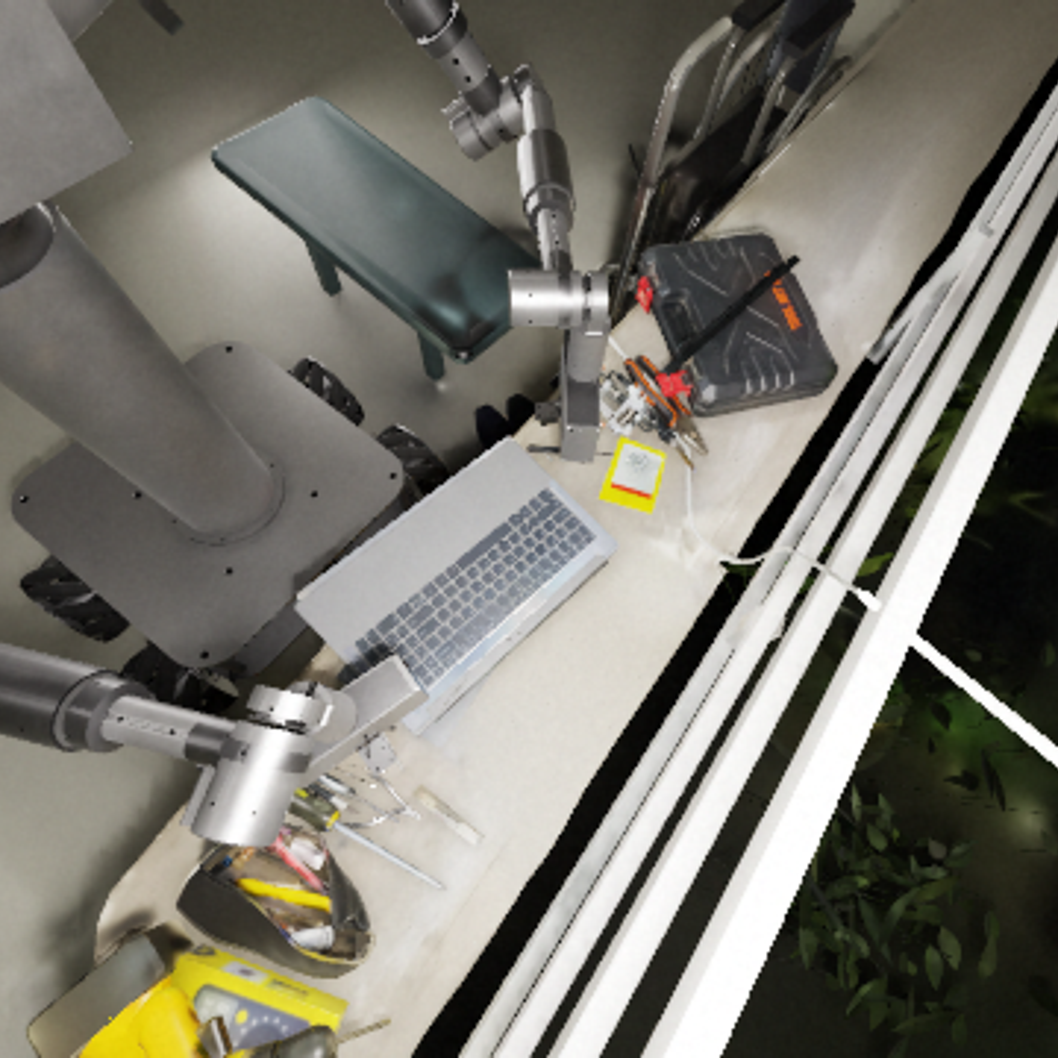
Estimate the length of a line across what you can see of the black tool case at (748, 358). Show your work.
Real size ≈ 14.9 cm
Edges: (725, 329), (783, 402)
Size in pixels = √((783 - 725)² + (402 - 329)²) = 93 px
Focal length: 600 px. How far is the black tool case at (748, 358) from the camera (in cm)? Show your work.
Distance = focal length · real size / size in pixels = 600 · 14.9 / 93 = 96.1 cm
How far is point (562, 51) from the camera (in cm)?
209.9
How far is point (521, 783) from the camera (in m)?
0.729
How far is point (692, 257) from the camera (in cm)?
98.9
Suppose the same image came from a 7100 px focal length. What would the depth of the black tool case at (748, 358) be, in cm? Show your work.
Distance = focal length · real size / size in pixels = 7100 · 14.9 / 93 = 1137.5 cm
